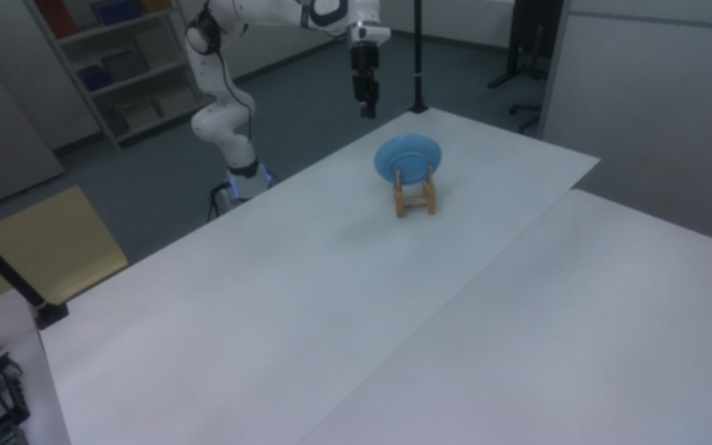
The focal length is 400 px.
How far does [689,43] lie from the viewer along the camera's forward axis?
54.65 inches

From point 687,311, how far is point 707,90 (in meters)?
1.01

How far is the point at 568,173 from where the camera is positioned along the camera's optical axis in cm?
129.6

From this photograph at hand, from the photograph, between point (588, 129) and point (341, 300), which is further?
point (588, 129)

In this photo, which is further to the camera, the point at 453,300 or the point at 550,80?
the point at 550,80

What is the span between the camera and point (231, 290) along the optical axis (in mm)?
1107

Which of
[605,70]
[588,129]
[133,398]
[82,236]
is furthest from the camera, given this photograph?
[588,129]

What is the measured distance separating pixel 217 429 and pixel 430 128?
130.9 centimetres

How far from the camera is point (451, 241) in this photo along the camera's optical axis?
3.713 ft

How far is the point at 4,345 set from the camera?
111.6 centimetres

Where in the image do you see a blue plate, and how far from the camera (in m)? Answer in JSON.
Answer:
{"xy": [411, 166], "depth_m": 1.142}

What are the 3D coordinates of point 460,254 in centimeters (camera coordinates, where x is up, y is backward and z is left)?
(-8.8, -108.9, -28.9)

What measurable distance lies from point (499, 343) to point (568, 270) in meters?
0.29

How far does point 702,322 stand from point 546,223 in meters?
0.41

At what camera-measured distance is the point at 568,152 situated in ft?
4.54

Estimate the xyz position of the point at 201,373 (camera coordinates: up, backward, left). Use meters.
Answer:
(-0.348, -0.920, 0.356)

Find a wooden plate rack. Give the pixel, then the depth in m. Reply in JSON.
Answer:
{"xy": [430, 192], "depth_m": 1.179}

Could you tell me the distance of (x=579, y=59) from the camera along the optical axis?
1698mm

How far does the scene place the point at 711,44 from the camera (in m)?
1.34
